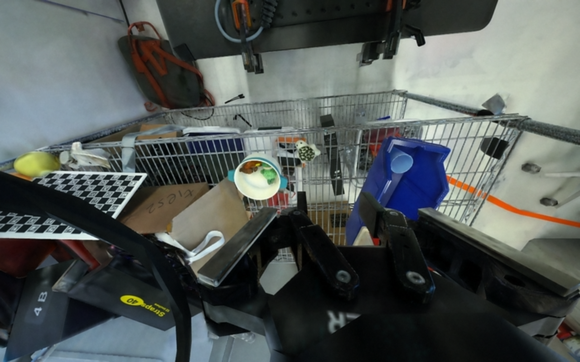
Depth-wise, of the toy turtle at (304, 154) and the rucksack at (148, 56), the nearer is the toy turtle.
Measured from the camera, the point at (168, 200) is 52.5 centimeters away.
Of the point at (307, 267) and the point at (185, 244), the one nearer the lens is the point at (307, 267).
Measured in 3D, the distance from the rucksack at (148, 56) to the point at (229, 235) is 100.9 centimeters.
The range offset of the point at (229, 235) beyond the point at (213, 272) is 50.2 centimeters.
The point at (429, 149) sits 41.6 centimeters from the camera.
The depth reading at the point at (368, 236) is 44.5 centimeters.
